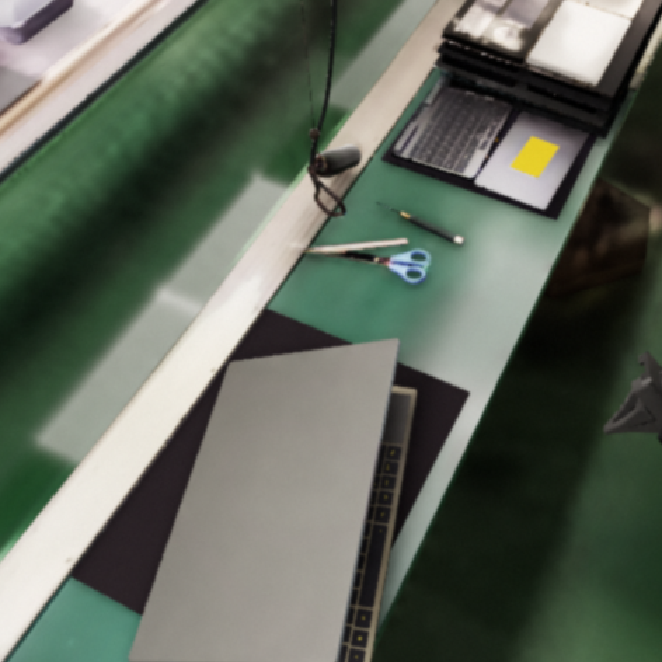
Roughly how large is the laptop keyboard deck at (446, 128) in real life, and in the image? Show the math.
Physical size ≈ 14.4 cm
Endpoints: (412, 118), (494, 144)
Apparent size = sqrt((494 - 412)^2 + (144 - 118)^2) = 86 px
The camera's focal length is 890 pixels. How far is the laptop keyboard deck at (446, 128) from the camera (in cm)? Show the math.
Depth = focal length * physical size / apparent size = 890 * 14.4 / 86 = 149.0 cm
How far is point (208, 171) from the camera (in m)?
1.42
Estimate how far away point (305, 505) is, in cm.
94.1
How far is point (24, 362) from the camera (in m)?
1.18
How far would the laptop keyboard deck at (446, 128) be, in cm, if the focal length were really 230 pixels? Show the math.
Depth = focal length * physical size / apparent size = 230 * 14.4 / 86 = 38.5 cm
